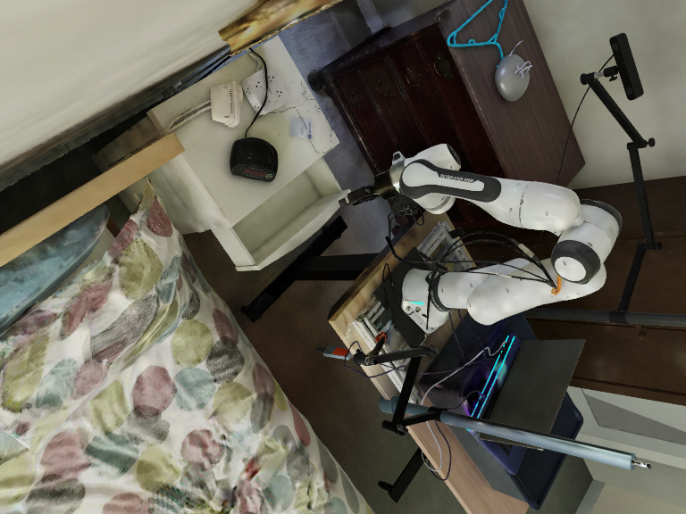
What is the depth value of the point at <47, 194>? 1.87 metres
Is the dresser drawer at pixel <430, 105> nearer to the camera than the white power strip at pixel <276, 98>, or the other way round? The white power strip
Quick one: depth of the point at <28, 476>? 1.45 metres
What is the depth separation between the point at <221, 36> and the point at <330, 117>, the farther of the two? 1.52 metres
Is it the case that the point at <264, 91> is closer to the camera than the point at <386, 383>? Yep
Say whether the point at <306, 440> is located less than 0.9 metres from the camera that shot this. Nope
